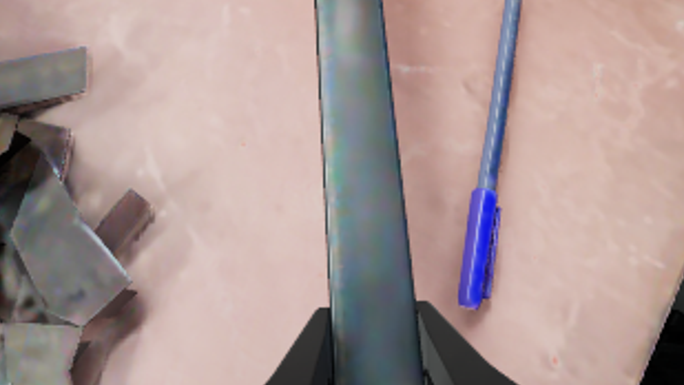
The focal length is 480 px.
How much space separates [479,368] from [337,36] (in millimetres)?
91

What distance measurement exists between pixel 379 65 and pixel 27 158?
165 mm

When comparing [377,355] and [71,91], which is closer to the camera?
[377,355]

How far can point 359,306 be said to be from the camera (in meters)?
0.109

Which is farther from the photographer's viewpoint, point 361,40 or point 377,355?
point 361,40

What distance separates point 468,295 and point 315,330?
0.092 m

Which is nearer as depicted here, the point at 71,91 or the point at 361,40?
the point at 361,40

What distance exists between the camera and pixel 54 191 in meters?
0.183

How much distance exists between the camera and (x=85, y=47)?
0.718 ft

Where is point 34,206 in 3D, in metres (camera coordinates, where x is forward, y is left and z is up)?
(0.182, 0.115, -0.005)

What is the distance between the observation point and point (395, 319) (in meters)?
0.108

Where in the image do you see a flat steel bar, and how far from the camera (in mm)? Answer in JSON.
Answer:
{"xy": [366, 211], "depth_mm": 115}

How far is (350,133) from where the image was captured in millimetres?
121

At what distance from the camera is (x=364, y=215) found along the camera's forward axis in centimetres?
11.5

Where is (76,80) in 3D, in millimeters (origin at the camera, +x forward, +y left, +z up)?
(215, 120, 51)

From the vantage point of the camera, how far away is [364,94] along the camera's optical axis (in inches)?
4.88

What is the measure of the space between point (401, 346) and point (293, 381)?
0.113 ft

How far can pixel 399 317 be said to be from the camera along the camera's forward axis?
108mm
